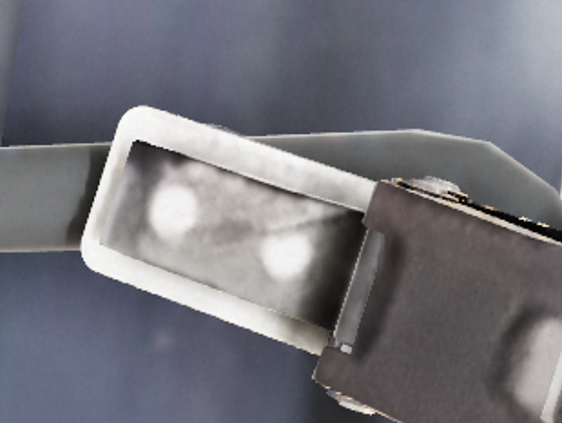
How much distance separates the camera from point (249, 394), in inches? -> The camera is 20.6 inches from point (249, 394).
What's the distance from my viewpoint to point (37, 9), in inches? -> I'd say 20.7 inches.
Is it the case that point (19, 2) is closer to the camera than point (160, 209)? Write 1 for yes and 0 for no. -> 0
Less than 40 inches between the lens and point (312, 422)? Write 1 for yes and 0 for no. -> 1
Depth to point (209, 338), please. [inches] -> 20.4 inches.
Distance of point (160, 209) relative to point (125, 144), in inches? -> ~0.6 inches
